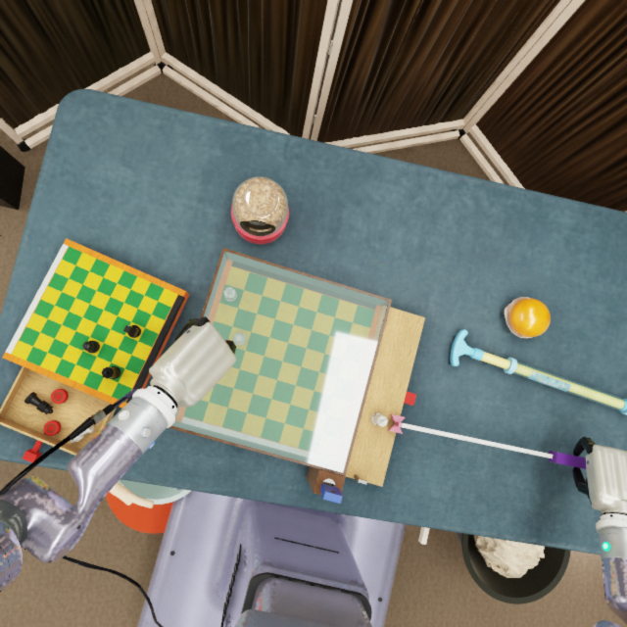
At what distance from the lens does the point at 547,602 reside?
5.338 ft

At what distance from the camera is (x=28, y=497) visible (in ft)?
1.628

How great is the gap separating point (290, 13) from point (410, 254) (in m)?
0.637

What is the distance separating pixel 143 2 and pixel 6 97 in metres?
0.482

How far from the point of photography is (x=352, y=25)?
104.6cm

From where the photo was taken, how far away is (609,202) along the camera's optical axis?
1402 millimetres

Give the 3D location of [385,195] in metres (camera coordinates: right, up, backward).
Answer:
(0.146, 0.240, -0.964)

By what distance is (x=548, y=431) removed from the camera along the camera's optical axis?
3.105ft

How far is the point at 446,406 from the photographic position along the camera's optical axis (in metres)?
0.929

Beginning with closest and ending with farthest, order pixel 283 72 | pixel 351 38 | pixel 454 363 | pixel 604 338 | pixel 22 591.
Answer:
pixel 454 363 < pixel 604 338 < pixel 351 38 < pixel 283 72 < pixel 22 591

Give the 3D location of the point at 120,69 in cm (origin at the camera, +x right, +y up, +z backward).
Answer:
(-63.4, 80.1, -155.5)

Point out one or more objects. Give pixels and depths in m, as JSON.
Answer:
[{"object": "jar", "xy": [268, 202], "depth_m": 0.824}, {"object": "water gun", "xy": [565, 386], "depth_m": 0.932}, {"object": "long thin stick", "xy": [577, 459], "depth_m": 0.874}, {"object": "orange ball", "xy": [525, 313], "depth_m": 0.906}]

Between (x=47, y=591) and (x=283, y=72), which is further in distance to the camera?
(x=47, y=591)

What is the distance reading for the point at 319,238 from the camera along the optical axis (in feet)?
3.079

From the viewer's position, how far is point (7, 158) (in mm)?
1479

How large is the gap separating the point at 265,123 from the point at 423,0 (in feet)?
2.241

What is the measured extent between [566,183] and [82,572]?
1.944 meters

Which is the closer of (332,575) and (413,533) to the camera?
(332,575)
